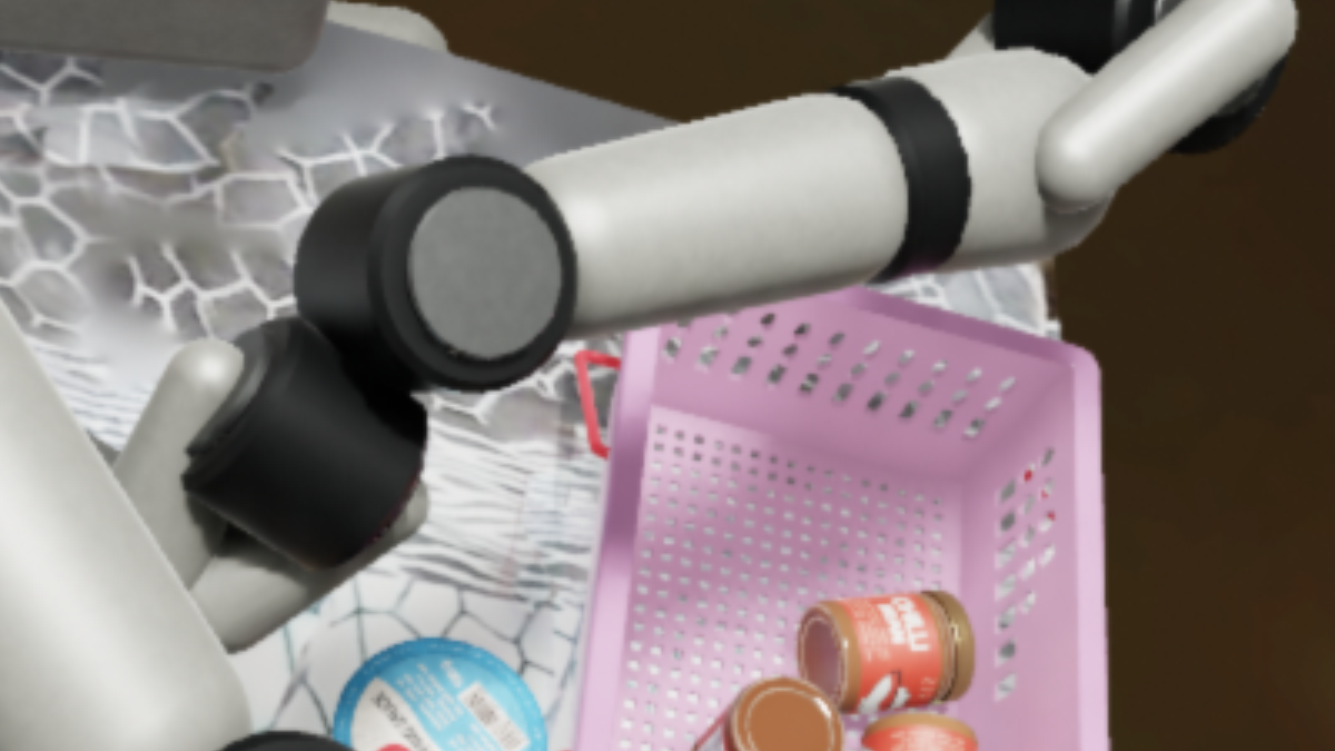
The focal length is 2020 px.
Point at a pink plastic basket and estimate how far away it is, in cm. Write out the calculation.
Pixel: (1066, 719)
Edges: (578, 668), (1107, 739)
Apparent span = sqrt((1107 - 578)^2 + (739 - 668)^2) = 534 px
True span ≈ 21.1 cm
Depth = focal length * true span / apparent span = 2020 * 21.1 / 534 = 79.8 cm
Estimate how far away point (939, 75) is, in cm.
63.8
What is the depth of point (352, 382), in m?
0.554
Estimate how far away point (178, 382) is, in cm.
54.6
